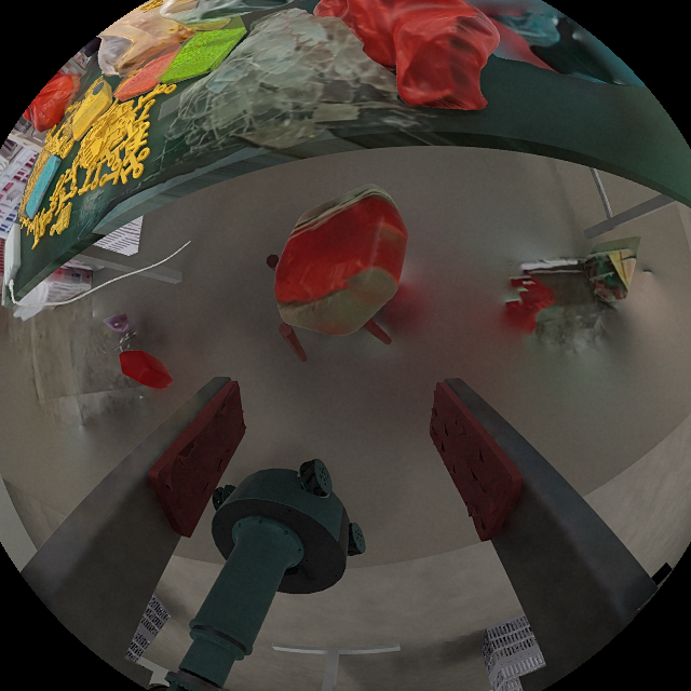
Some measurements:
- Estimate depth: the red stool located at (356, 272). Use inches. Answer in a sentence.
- The estimated depth of the red stool located at (356, 272) from the camera is 13.2 inches.
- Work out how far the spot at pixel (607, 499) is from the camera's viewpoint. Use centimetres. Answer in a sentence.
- The spot at pixel (607, 499) has a depth from the camera of 88.0 centimetres.
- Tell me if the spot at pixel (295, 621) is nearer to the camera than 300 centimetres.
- yes
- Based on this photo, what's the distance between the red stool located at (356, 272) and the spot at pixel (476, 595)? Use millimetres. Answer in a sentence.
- Measured point to point, the red stool located at (356, 272) and the spot at pixel (476, 595) are 1783 millimetres apart.
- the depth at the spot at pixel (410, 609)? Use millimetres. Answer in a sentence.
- The camera sees the spot at pixel (410, 609) at a depth of 986 millimetres.
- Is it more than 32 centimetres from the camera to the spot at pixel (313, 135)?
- no
